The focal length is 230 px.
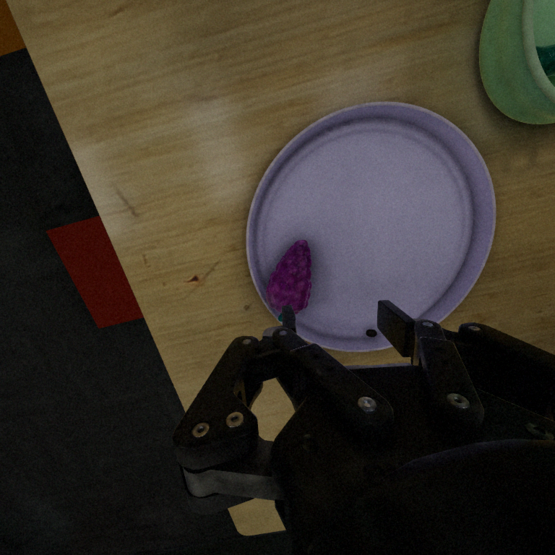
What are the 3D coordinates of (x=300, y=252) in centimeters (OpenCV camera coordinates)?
(2.3, -2.5, 22.5)

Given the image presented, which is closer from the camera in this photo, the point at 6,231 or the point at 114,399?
the point at 6,231

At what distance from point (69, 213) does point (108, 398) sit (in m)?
1.033

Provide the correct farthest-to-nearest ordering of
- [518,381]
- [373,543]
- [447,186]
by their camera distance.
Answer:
[447,186] → [518,381] → [373,543]

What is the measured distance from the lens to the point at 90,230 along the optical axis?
41.17 inches

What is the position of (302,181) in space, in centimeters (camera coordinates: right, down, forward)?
(2.5, -9.7, 22.9)

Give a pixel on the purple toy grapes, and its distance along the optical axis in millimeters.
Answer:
[293, 269], 219 millimeters

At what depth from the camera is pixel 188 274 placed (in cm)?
25.8

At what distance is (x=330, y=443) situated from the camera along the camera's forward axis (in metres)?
0.062

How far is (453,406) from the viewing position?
64 millimetres

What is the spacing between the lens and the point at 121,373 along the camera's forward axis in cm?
127.5

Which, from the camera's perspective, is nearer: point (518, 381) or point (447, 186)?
point (518, 381)

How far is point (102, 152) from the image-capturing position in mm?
223

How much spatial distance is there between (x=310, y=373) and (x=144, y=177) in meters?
0.247

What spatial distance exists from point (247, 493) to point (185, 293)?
0.745ft

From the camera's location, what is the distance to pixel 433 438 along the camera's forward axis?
0.203 ft

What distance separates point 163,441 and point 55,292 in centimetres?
106.4

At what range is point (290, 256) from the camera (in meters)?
0.226
